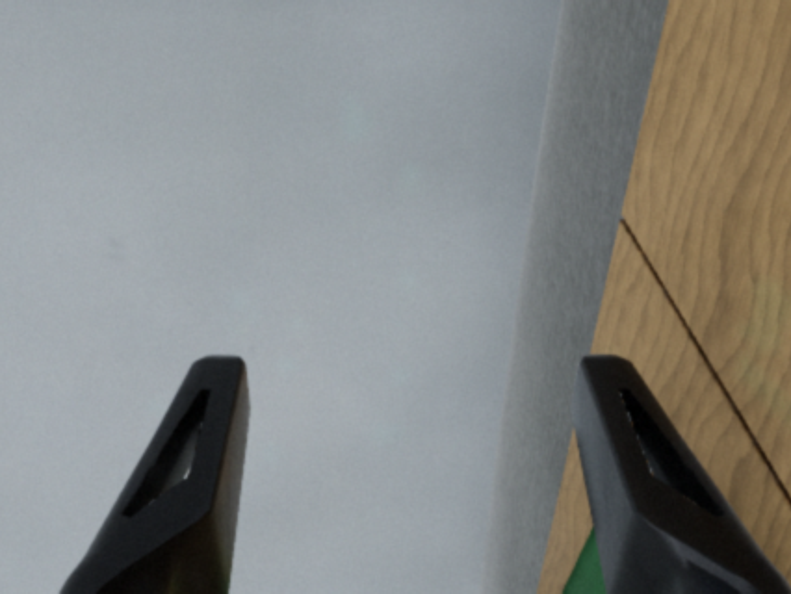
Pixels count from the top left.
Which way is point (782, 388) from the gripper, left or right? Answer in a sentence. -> It's right for point (782, 388).
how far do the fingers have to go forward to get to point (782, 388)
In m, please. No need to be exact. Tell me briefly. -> Still 0.04 m.
